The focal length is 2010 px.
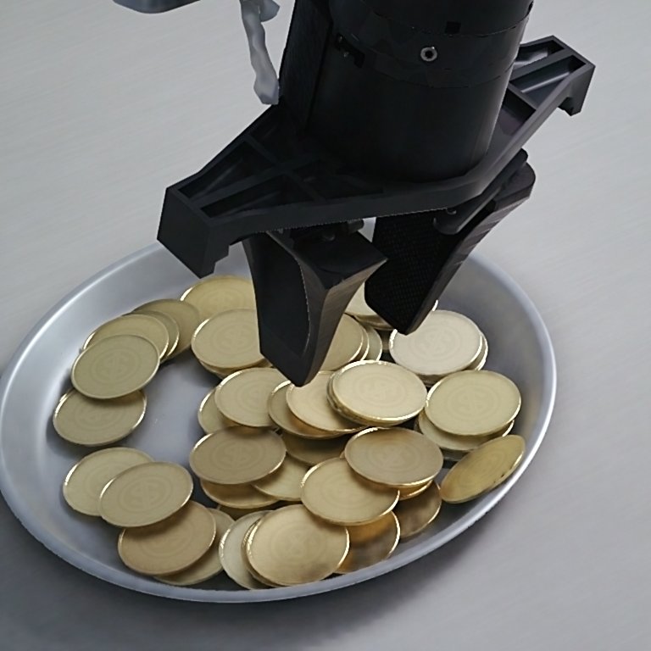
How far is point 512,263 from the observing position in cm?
77.4

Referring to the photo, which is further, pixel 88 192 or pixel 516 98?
pixel 88 192

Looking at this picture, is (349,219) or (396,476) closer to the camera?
(349,219)

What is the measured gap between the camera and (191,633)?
65.0 centimetres

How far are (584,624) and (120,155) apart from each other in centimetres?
33.0

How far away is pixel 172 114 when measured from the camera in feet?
2.888

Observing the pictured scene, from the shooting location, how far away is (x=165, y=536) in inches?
26.57

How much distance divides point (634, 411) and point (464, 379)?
2.39 inches

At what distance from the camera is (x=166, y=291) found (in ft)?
2.556

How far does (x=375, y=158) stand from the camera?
1.897 ft

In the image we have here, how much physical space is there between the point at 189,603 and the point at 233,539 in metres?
0.026

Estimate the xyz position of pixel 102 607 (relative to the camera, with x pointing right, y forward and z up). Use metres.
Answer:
(-0.074, 0.664, -0.093)

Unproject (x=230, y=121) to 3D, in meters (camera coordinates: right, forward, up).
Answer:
(-0.041, 0.871, 0.088)

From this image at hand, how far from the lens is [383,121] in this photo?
0.570m

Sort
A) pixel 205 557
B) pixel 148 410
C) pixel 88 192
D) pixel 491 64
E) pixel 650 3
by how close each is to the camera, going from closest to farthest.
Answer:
pixel 491 64 → pixel 205 557 → pixel 148 410 → pixel 88 192 → pixel 650 3

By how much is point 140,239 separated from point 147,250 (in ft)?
0.123

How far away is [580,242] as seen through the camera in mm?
778

